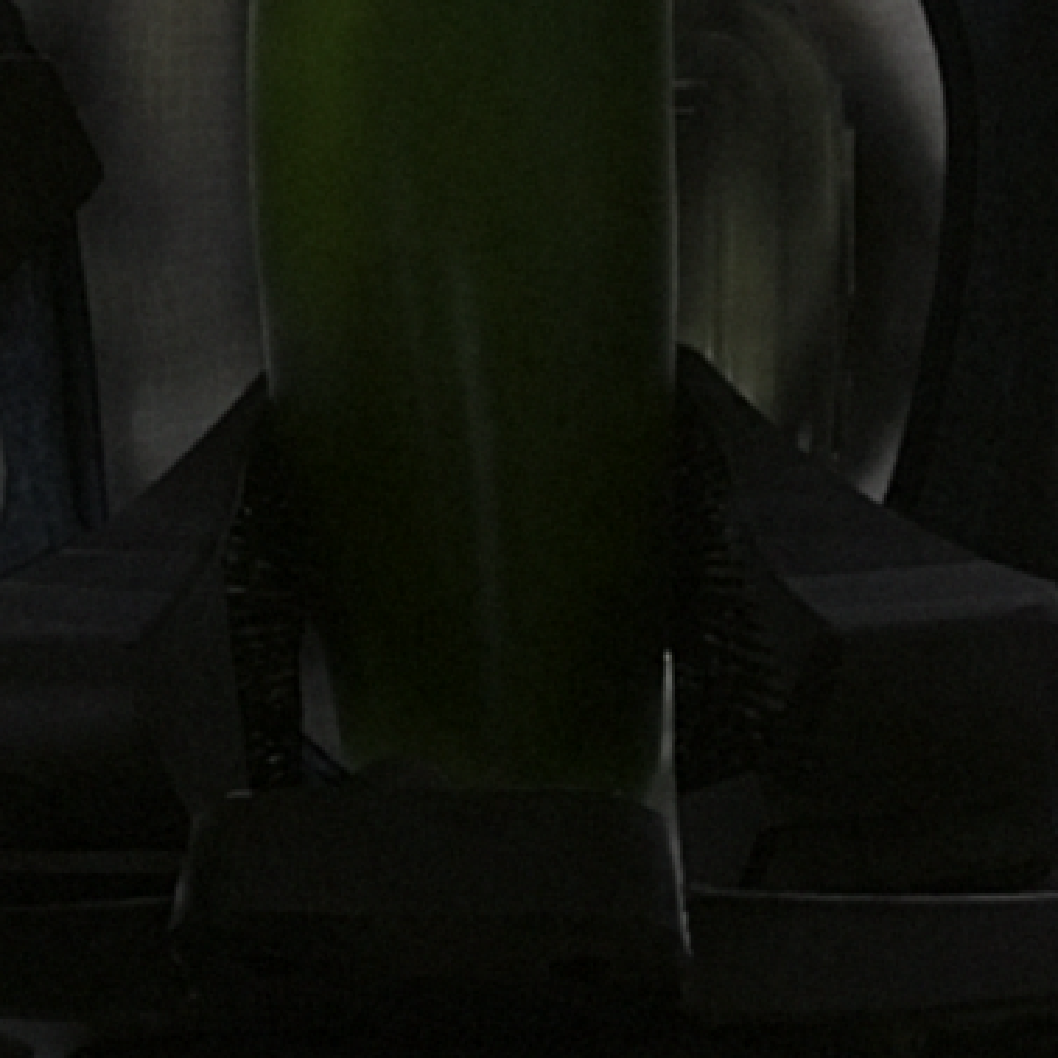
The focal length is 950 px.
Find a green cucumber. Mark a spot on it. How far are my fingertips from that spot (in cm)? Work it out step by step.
Where the fingertips would meet: at (482, 413), depth ≈ 12.8 cm
Green cucumber: at (499, 435), depth ≈ 8.2 cm
Forward = object depth - fingertip depth = 8.2 - 12.8 = -4.6 cm
Right of the fingertips ≈ 0.2 cm
Down from the fingertips ≈ 0.1 cm
Distance = sqrt(forward^2 + right^2 + down^2) = sqrt((-4.6)^2 + 0.2^2 + 0.1^2) = 4.6 cm
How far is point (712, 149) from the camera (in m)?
0.17
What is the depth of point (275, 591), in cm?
10.7
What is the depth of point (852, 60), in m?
0.21
